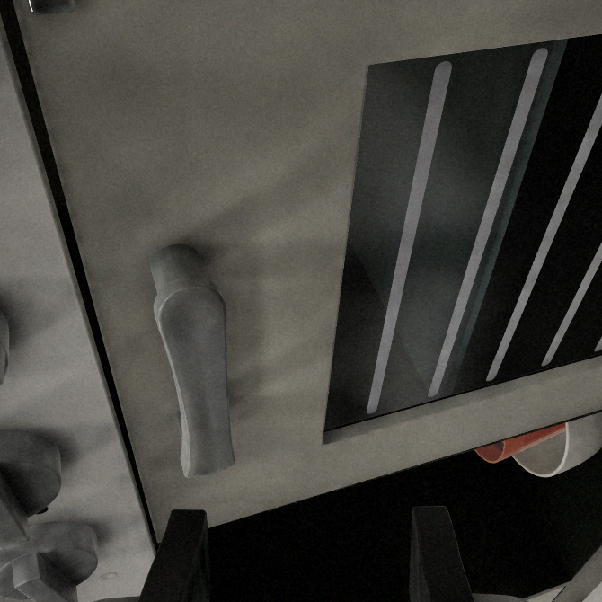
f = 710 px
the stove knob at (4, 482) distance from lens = 9 inches
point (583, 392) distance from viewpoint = 15 inches
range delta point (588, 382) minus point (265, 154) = 7 inches
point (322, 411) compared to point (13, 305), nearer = Point (13, 305)
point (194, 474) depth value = 10 inches
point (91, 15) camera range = 6 inches
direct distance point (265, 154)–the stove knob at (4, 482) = 5 inches
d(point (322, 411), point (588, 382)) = 6 inches
